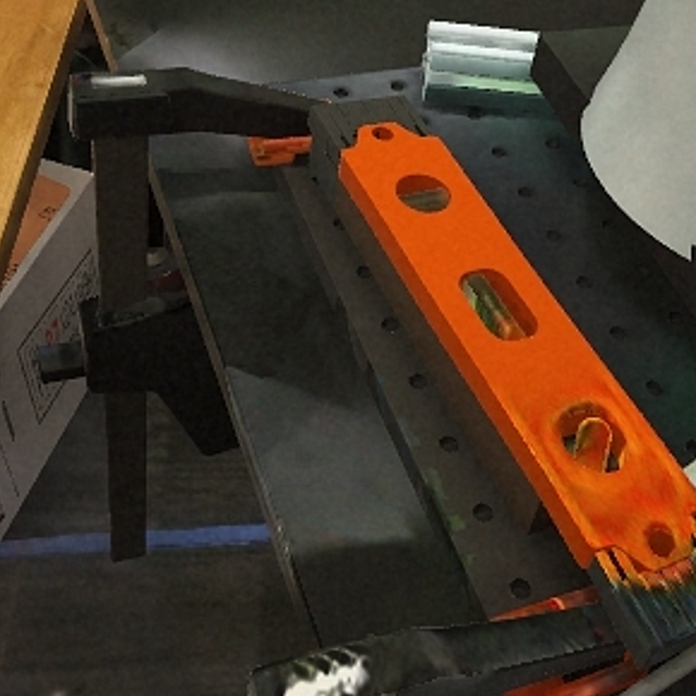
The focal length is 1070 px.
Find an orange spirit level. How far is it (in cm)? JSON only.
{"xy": [565, 406], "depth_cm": 30.7}
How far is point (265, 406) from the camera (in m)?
0.338
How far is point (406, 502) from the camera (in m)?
0.322
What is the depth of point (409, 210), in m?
0.359
